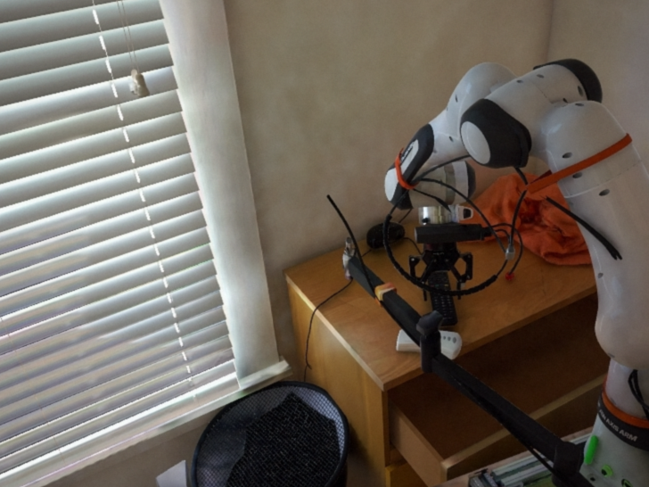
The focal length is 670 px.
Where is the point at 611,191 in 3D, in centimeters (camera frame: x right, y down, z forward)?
(37.3, -6.8, 87.0)

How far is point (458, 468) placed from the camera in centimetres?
123.0

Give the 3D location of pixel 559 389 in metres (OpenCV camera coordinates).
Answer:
(0.553, 0.343, 1.575)

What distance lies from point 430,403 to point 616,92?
0.901 m

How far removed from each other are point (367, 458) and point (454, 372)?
2.870 ft

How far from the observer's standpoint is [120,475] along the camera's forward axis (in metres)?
1.772

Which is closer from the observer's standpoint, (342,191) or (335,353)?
(335,353)

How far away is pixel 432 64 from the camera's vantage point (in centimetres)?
166.6

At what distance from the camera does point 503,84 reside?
3.356 ft

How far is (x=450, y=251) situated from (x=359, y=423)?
453 millimetres

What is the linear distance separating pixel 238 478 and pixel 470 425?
56.7cm

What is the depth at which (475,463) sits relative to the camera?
1251mm

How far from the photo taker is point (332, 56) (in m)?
1.518

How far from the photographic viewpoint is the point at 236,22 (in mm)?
1374

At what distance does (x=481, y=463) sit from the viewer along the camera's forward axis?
126.2 cm

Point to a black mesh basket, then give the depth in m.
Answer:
[340,476], 1.543 m

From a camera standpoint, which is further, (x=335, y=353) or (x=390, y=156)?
(x=390, y=156)
